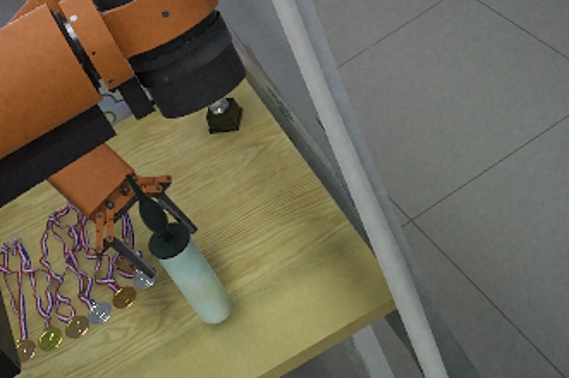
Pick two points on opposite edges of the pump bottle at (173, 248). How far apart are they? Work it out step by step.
Actual span ≈ 5.0 cm
Endpoints: (158, 260), (190, 235)
Span in pixels = sqrt((190 - 158)^2 + (260 - 235)^2) = 41 px
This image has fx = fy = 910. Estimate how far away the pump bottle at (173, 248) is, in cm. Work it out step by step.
Distance = focal length * actual span / span in pixels = 910 * 5.0 / 41 = 111.0 cm
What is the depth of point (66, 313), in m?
1.333
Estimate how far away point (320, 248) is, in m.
1.251
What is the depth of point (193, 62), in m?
0.650
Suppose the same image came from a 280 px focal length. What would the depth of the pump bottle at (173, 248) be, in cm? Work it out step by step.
Distance = focal length * actual span / span in pixels = 280 * 5.0 / 41 = 34.1 cm
